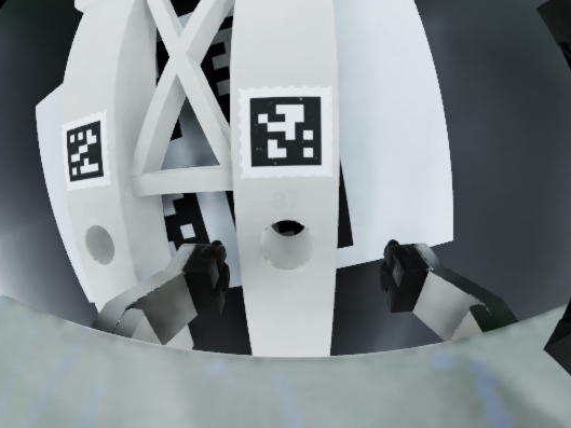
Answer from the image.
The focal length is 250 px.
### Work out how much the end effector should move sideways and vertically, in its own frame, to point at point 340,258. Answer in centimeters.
right: 1.6, down: 1.3

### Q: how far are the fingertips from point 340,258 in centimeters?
2.8

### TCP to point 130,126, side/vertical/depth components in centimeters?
left: 6.2, up: 4.9, forward: 0.9

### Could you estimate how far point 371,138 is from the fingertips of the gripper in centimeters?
5.5

